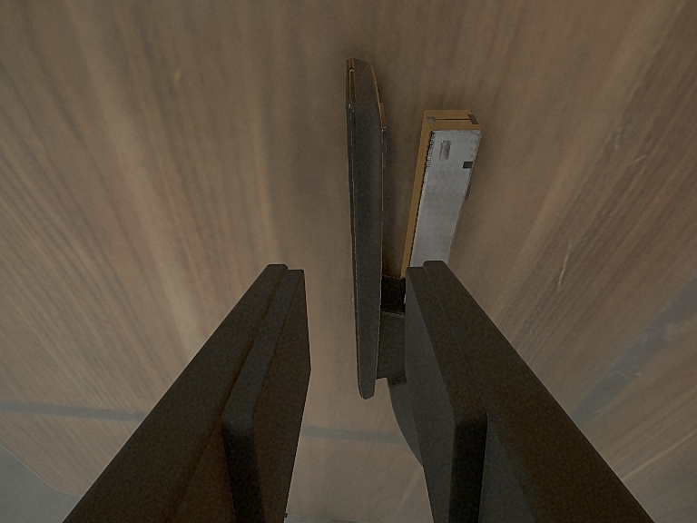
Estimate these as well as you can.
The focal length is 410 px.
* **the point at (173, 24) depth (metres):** 0.133
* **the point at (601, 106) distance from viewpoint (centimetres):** 14.2
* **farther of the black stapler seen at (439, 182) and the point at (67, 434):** point at (67, 434)
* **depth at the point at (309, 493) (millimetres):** 428
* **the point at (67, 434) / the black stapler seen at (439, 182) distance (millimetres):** 399
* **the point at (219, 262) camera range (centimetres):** 20.6
